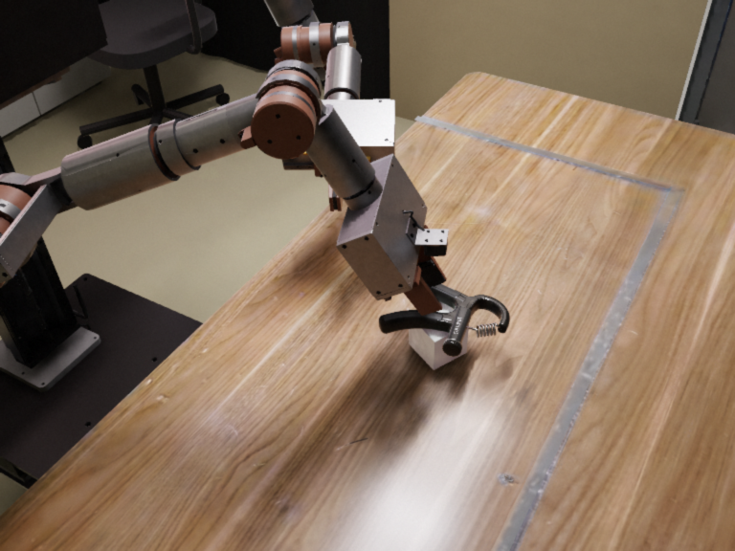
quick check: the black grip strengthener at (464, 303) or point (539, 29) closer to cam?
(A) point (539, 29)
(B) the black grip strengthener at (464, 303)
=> B
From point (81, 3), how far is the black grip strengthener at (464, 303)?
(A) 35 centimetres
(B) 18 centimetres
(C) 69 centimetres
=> C
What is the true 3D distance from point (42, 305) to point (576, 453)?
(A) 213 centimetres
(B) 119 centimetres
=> B
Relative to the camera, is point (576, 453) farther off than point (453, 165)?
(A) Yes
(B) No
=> B
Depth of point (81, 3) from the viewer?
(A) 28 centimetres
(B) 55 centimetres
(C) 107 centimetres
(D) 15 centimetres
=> C
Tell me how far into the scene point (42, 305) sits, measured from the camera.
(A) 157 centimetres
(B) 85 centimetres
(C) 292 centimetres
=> A
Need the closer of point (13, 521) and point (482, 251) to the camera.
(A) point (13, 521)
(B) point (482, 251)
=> A
